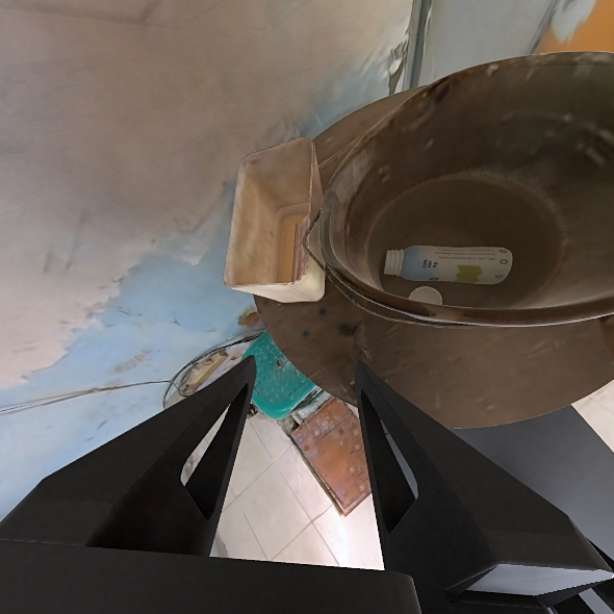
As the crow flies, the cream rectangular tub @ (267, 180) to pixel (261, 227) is 0.07 metres.
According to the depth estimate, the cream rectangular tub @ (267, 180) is 0.32 metres from the camera.
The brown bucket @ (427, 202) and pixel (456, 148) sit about 0.06 metres from each other.
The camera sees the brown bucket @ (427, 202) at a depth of 0.24 metres.
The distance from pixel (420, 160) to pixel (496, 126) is 0.07 metres.
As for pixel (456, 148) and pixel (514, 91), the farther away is pixel (456, 148).
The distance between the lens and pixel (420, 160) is 0.23 metres.
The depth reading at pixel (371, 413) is 0.09 metres.
